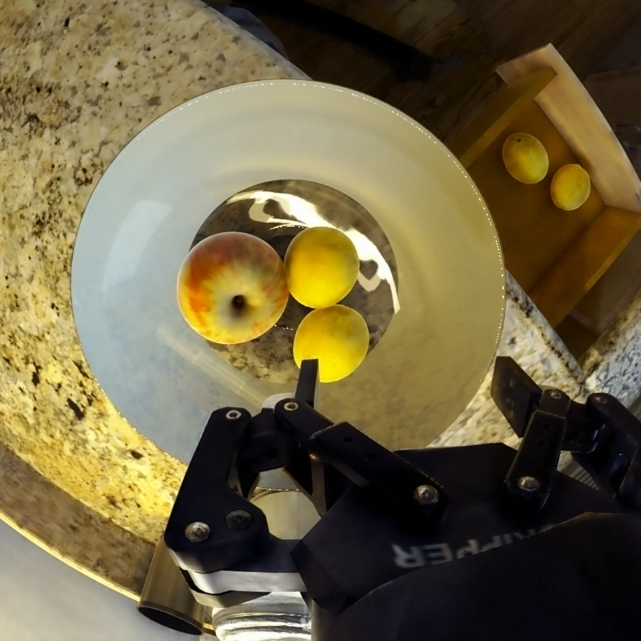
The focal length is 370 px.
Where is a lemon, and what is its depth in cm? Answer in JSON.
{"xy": [333, 325], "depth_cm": 26.7}
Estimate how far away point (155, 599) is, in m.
0.333
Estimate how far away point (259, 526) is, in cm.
6.9
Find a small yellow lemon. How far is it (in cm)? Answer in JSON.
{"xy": [308, 269], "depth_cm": 24.9}
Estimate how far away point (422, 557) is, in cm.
6.3
